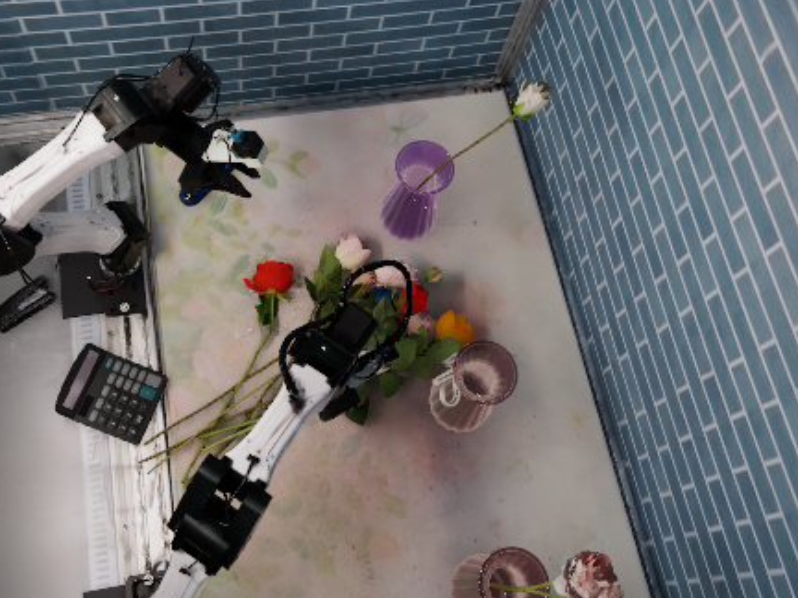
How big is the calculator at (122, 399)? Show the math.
Actual span ~ 15.2 cm
Opposite edges: (66, 375), (155, 413)
Apparent span = sqrt((155 - 66)**2 + (413 - 375)**2) = 97 px
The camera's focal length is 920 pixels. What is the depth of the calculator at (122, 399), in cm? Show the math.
Depth = focal length * actual span / apparent span = 920 * 15.2 / 97 = 144.2 cm
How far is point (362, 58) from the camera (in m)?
1.742
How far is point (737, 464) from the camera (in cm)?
120.5
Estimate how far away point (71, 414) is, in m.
1.460
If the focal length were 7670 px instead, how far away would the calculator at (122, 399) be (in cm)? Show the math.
Depth = focal length * actual span / apparent span = 7670 * 15.2 / 97 = 1201.9 cm
